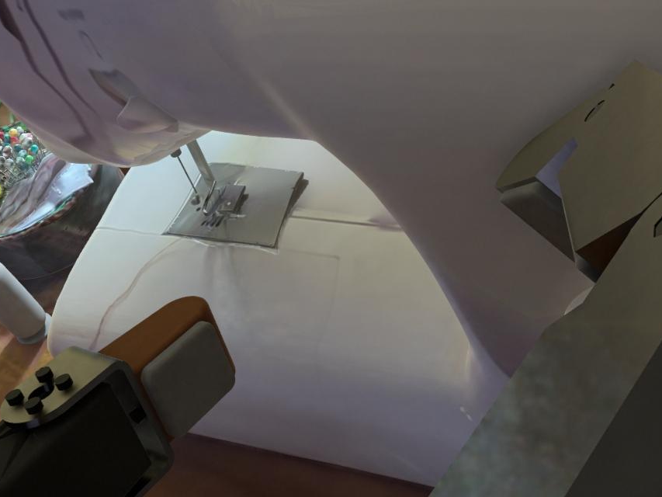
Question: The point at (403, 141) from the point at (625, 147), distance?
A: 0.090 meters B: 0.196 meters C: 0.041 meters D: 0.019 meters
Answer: A: 0.090 meters

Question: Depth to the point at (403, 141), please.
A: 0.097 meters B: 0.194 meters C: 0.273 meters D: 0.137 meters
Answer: B: 0.194 meters

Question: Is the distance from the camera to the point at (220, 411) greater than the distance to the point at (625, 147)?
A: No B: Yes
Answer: B: Yes

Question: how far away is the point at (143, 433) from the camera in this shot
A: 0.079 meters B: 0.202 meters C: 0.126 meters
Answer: B: 0.202 meters

